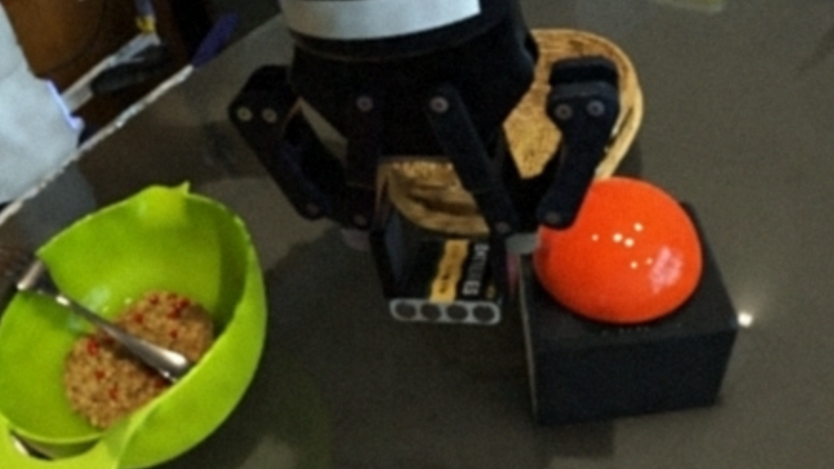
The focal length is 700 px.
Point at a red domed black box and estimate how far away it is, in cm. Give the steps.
Location: (621, 351)
Endpoints: (521, 309), (725, 285)
Span in pixels = √((725 - 521)² + (309 - 285)²) = 205 px
Actual span ≈ 10.5 cm
Distance from the camera = focal length × actual span / span in pixels = 700 × 10.5 / 205 = 35.9 cm
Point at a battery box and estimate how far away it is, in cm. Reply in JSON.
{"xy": [456, 296], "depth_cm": 28.0}
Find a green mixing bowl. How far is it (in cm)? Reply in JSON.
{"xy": [29, 334], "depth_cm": 39.7}
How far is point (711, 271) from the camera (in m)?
0.348
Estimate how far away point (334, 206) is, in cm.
26.4
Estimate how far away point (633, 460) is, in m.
0.362
